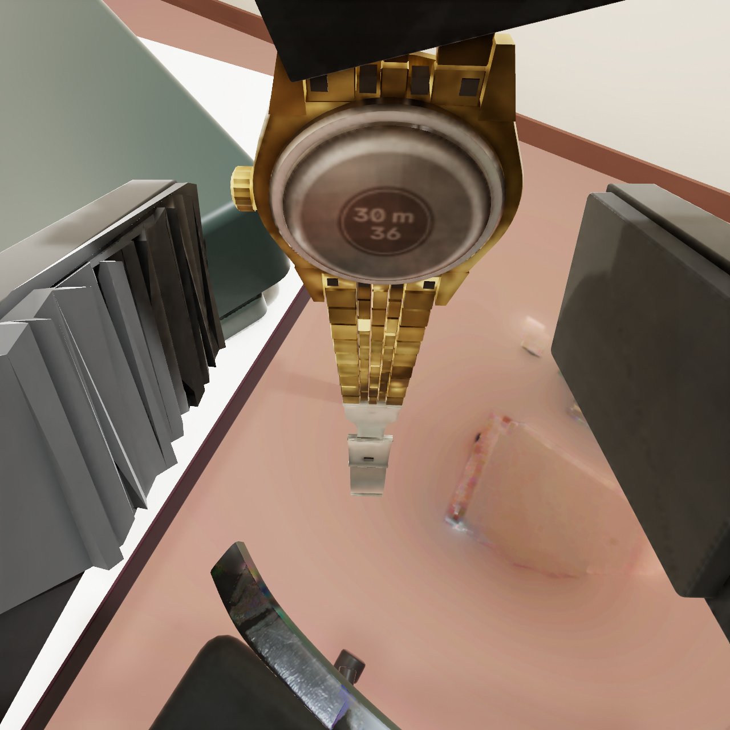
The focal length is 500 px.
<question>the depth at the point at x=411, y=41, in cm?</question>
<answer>3.8 cm</answer>
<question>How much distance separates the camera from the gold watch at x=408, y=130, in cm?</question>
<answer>5.4 cm</answer>
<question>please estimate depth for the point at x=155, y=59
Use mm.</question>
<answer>408 mm</answer>
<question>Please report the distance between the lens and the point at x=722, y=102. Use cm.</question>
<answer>125.3 cm</answer>
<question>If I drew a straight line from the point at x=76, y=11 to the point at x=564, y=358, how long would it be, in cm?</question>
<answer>55.1 cm</answer>
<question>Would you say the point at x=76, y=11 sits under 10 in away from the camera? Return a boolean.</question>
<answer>False</answer>
